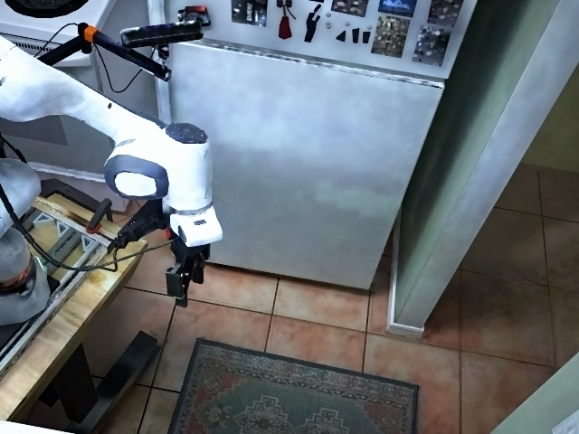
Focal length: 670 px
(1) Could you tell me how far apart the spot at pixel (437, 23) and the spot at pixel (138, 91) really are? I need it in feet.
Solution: Around 4.3 ft, point to point.
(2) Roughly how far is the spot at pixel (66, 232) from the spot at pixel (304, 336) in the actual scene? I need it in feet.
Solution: Just about 3.4 ft.
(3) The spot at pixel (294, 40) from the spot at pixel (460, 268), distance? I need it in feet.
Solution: Estimated: 4.5 ft.
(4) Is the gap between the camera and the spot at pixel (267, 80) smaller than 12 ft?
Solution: Yep.
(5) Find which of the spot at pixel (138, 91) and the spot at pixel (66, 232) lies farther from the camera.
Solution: I'd go with the spot at pixel (138, 91).
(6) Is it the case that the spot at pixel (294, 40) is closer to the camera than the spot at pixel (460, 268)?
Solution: Yep.
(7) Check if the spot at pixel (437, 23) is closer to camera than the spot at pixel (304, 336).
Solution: Yep.
